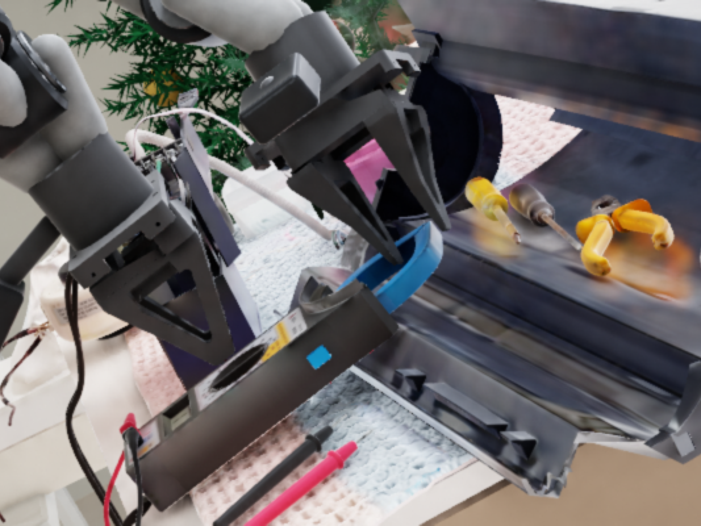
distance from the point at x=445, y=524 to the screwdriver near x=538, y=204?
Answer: 1.0 ft
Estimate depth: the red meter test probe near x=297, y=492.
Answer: 4.5 ft
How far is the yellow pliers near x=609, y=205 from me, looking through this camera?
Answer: 5.0 ft
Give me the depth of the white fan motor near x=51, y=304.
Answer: 6.1 ft
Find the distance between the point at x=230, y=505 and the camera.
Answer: 4.6 ft
